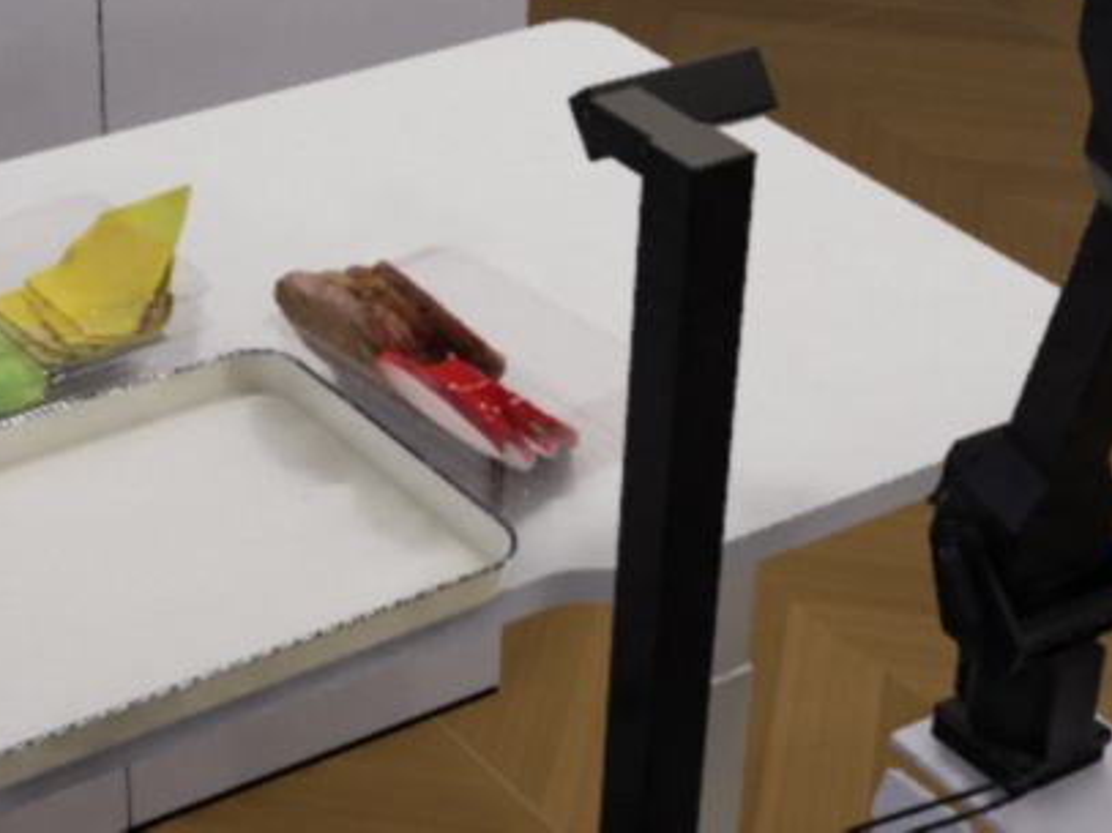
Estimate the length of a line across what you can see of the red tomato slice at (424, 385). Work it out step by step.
Actual size ~ 7.7 cm
Opposite edges: (379, 357), (502, 434)
Size in the image = sqrt((502 - 379)**2 + (434 - 357)**2) = 145 px
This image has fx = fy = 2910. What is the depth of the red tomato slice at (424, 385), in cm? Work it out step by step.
Depth = focal length * actual size / size in the image = 2910 * 7.7 / 145 = 154.5 cm
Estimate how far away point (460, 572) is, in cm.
150.3
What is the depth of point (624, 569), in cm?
112.6
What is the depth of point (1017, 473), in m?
1.36
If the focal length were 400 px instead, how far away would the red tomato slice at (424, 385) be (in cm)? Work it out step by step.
Depth = focal length * actual size / size in the image = 400 * 7.7 / 145 = 21.2 cm
